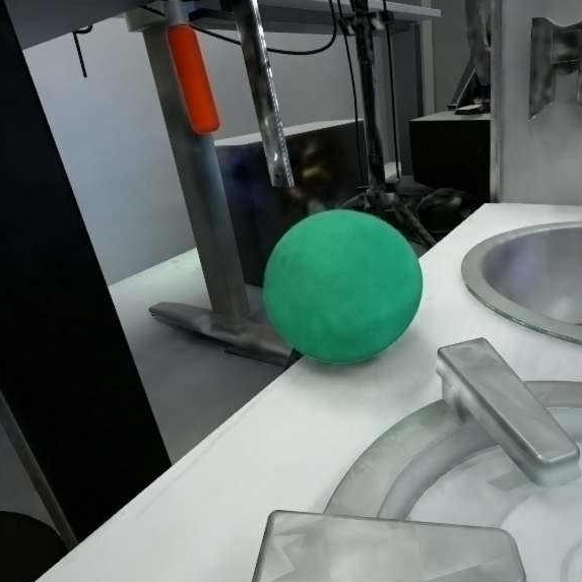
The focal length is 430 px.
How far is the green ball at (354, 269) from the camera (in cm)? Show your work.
Physical span ~ 6.1 cm
Edge pixels: (293, 347), (391, 224)
Span in pixels = sqrt((391 - 293)**2 + (347 - 224)**2) = 157 px
Depth = focal length * physical span / span in pixels = 430 * 6.1 / 157 = 16.7 cm
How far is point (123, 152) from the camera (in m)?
1.566
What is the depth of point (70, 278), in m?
0.288
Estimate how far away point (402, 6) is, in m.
1.425
